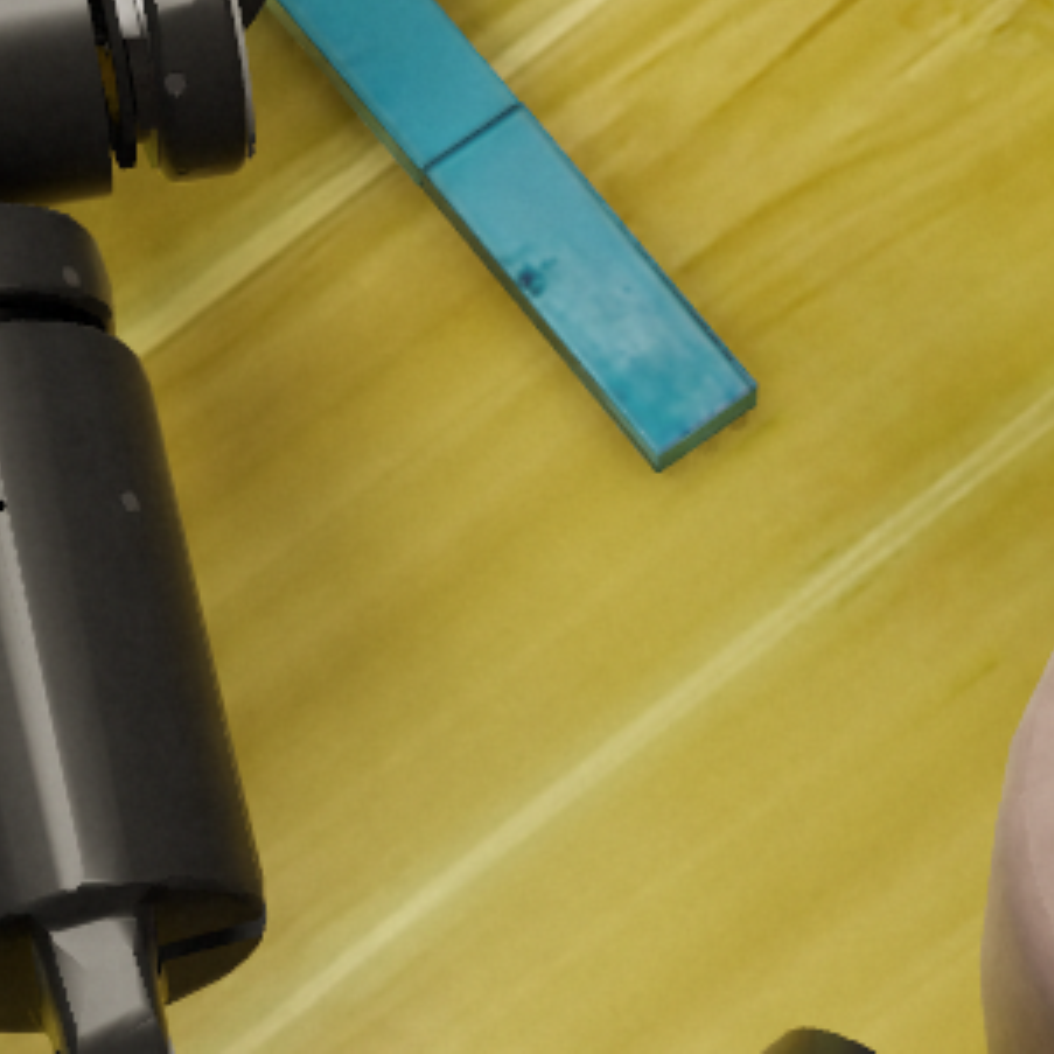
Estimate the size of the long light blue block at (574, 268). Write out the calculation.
True size ≈ 9.0 cm
Edges: (466, 136), (713, 436)
Size in the image = √((713 − 466)² + (436 − 136)²) = 389 px
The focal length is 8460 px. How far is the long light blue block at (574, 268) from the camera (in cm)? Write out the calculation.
Depth = focal length × true size ÷ size in the image = 8460 × 9.0 ÷ 389 = 195.7 cm
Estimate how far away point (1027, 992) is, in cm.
125.3
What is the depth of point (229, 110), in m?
1.563
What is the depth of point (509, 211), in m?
1.896
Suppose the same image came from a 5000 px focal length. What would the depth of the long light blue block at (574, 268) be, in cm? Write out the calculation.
Depth = focal length × true size ÷ size in the image = 5000 × 9.0 ÷ 389 = 115.7 cm
